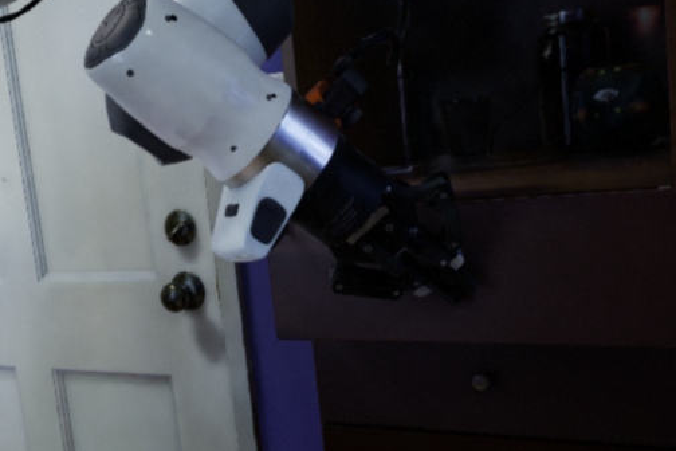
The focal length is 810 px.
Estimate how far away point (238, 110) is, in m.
0.56
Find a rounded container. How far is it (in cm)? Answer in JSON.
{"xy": [635, 112], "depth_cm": 88.9}
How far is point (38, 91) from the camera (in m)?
1.53
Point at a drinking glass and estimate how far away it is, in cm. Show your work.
Pixel: (467, 125)
Edges: (442, 130), (490, 124)
Size in pixels = √((490 - 442)² + (130 - 124)²) = 48 px
Physical size ≈ 6.2 cm
Depth = focal length · physical size / size in pixels = 810 · 6.2 / 48 = 104.6 cm
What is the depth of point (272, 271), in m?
0.77
